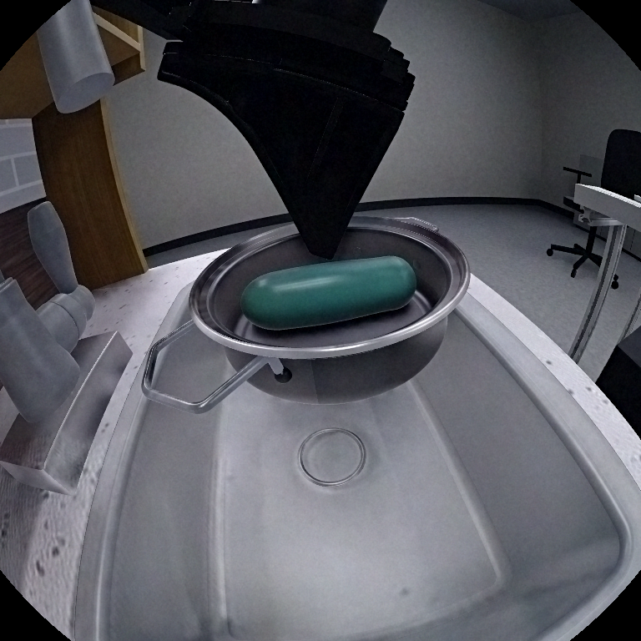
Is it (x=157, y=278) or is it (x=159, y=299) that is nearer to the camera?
(x=159, y=299)

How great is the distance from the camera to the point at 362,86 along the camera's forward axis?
75mm

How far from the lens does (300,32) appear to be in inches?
2.27

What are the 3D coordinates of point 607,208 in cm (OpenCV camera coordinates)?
(25.9, -10.1, 14.2)

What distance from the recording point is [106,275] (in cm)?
25.0

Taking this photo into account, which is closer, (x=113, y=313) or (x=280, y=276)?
(x=280, y=276)

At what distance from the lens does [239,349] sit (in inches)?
2.53

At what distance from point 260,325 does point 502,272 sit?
1.77 meters

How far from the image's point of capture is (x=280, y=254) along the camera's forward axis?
0.14 m

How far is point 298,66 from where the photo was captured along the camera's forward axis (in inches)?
2.74

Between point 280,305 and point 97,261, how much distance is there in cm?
28.1

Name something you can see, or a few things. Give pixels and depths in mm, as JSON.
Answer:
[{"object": "green zucchini", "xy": [316, 299], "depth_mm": 99}, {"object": "tap lever", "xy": [49, 246], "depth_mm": 93}, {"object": "tap spout", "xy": [103, 91], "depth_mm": 44}]

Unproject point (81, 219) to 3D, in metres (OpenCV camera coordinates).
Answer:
(-0.258, -0.108, 0.210)

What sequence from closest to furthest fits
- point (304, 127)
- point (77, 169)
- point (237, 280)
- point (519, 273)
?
1. point (304, 127)
2. point (237, 280)
3. point (77, 169)
4. point (519, 273)

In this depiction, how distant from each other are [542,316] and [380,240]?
1.37 meters

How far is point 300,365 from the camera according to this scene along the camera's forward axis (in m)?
0.07

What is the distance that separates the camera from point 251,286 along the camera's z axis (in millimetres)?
103

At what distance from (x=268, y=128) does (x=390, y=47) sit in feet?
0.20
